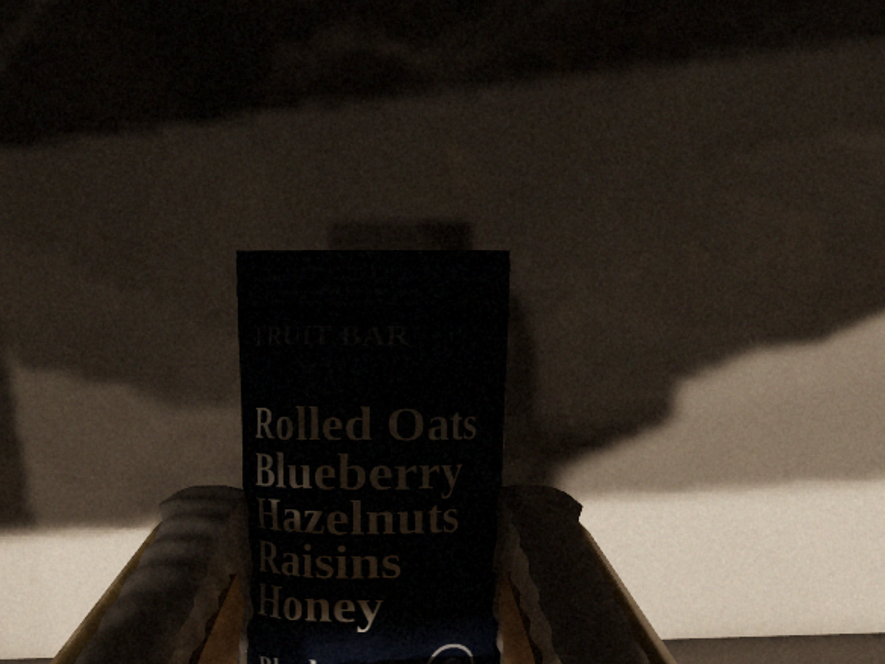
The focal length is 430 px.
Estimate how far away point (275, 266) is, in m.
0.097
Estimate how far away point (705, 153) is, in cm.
18.8
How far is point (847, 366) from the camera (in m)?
0.192
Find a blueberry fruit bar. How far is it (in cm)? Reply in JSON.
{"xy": [323, 366], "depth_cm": 9.1}
